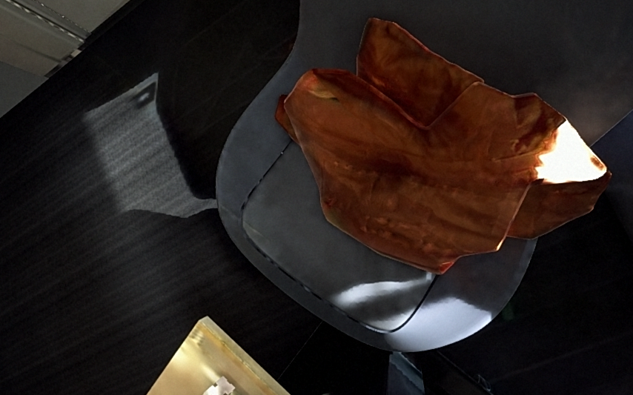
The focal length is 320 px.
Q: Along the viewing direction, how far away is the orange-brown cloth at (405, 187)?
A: approximately 0.561 metres
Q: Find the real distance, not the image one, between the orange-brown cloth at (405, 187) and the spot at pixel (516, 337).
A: approximately 0.729 metres
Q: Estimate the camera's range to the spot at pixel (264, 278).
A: approximately 1.166 metres
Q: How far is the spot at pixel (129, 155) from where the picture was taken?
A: approximately 1.364 metres
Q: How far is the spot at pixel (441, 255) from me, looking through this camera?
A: approximately 0.589 metres
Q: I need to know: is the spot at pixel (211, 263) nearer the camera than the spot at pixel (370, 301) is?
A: no
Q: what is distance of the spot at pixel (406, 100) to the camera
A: approximately 0.523 metres
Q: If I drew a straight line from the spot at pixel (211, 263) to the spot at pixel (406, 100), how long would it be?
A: approximately 0.985 metres
